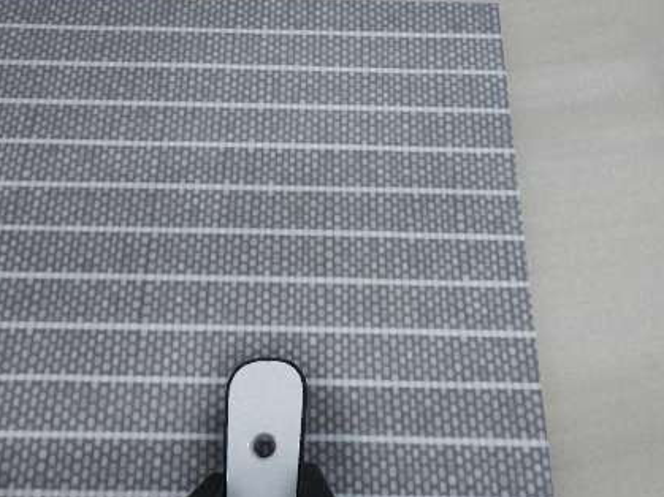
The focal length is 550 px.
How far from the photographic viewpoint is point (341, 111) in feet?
0.510

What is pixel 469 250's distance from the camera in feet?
0.470

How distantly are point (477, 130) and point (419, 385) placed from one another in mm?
73

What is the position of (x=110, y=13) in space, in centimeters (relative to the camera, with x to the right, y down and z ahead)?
(-6.6, -7.0, 16.3)

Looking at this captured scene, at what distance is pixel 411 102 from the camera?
0.158m

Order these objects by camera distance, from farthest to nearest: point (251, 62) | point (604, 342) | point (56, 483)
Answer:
point (251, 62), point (604, 342), point (56, 483)

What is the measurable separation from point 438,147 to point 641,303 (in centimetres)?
6.6

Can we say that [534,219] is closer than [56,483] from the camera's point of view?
No

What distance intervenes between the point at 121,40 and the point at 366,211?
0.089 meters

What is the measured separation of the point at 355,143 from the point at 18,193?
91 mm

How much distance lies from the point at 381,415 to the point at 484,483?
2.7 centimetres

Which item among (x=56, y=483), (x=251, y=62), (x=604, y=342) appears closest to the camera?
(x=56, y=483)

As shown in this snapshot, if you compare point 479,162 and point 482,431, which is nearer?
point 482,431

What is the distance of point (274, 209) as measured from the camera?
0.474 feet

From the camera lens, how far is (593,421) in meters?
0.133

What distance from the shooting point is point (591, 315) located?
14.2cm

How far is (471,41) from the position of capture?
6.53 inches

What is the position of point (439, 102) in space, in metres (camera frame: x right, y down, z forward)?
(0.031, -0.042, 0.158)

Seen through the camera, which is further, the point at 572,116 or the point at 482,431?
the point at 572,116

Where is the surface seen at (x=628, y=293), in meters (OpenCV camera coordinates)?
(0.077, 0.012, 0.144)

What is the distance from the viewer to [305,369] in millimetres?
131

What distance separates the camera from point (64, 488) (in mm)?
119

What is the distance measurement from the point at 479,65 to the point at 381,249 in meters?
0.065
